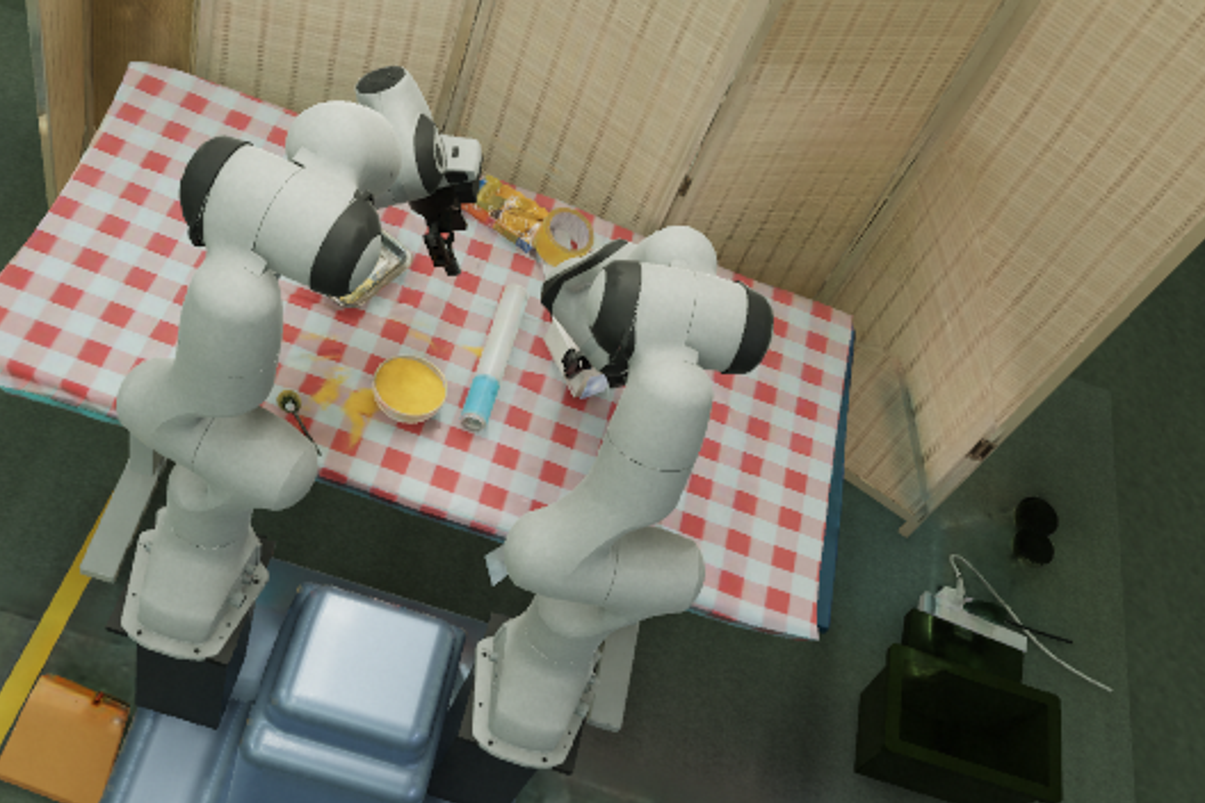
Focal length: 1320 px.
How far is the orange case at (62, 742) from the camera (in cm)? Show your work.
Actual span ≈ 21.0 cm
Opposite edges: (43, 795), (84, 687)
Span in pixels = √((84 - 43)² + (795 - 687)²) = 116 px
Depth = focal length · actual span / span in pixels = 1320 · 21.0 / 116 = 239.0 cm
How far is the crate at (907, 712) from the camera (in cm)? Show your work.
Actual span ≈ 43.1 cm
Opposite edges: (858, 702), (1060, 765)
Span in pixels = √((1060 - 858)² + (765 - 702)²) = 212 px
Depth = focal length · actual span / span in pixels = 1320 · 43.1 / 212 = 268.4 cm
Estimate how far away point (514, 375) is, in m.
2.201
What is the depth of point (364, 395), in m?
2.098
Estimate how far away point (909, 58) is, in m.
2.284
